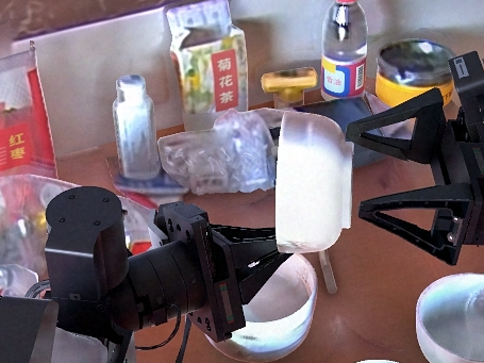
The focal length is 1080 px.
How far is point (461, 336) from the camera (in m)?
1.04
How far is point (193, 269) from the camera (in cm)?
83.8
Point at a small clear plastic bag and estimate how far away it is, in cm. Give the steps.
Location: (214, 162)
Opposite edges: (221, 115), (224, 192)
Apparent size = sqrt((224 - 221)^2 + (192 - 115)^2) = 77 px
Physical size: about 9.0 cm
Distance from the camera = focal length * physical size / apparent size = 1080 * 9.0 / 77 = 126.2 cm
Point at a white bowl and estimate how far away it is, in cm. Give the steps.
Location: (311, 188)
Opposite edges: (311, 252), (317, 115)
Apparent size = sqrt((317 - 311)^2 + (252 - 115)^2) = 137 px
Physical size: about 10.7 cm
Distance from the camera = focal length * physical size / apparent size = 1080 * 10.7 / 137 = 84.4 cm
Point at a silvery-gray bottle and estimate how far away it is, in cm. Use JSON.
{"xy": [143, 147], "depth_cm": 126.3}
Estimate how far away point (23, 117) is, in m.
1.19
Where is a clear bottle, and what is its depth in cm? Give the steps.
Location: (335, 73)
Opposite edges: (322, 48), (366, 50)
Apparent size = sqrt((366 - 322)^2 + (50 - 48)^2) = 44 px
Physical size: about 5.4 cm
Distance from the camera = focal length * physical size / apparent size = 1080 * 5.4 / 44 = 132.5 cm
